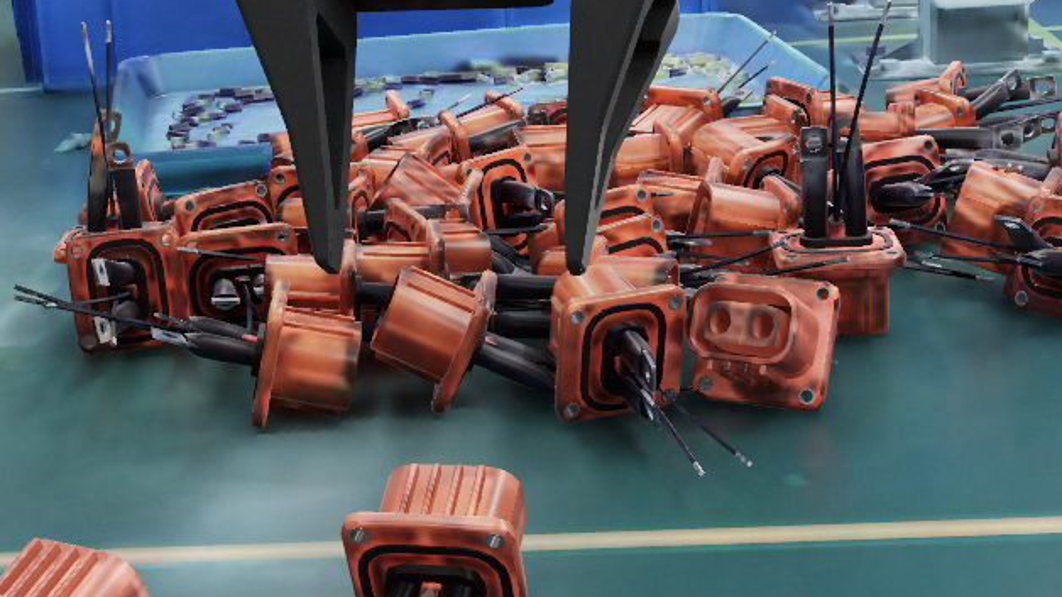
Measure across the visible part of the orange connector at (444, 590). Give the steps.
Physical span ≈ 4.0 cm
Opposite edges: (355, 594), (527, 587)
Span in pixels = √((527 − 355)² + (594 − 587)²) = 172 px
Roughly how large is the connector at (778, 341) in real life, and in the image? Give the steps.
Physical span ≈ 4.4 cm
Opposite edges: (685, 331), (833, 348)
Span in pixels = √((833 − 685)² + (348 − 331)²) = 149 px
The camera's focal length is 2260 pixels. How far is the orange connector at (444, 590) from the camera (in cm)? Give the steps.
Distance from the camera = focal length × physical span / span in pixels = 2260 × 4.0 / 172 = 52.6 cm
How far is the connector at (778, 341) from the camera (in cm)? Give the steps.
Distance from the camera = focal length × physical span / span in pixels = 2260 × 4.4 / 149 = 66.7 cm
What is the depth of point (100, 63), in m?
1.22
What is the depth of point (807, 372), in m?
0.65
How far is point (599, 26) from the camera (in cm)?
51.4
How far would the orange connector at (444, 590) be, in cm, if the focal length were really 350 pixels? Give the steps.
Distance from the camera = focal length × physical span / span in pixels = 350 × 4.0 / 172 = 8.1 cm
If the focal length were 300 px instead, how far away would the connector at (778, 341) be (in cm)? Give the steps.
Distance from the camera = focal length × physical span / span in pixels = 300 × 4.4 / 149 = 8.9 cm
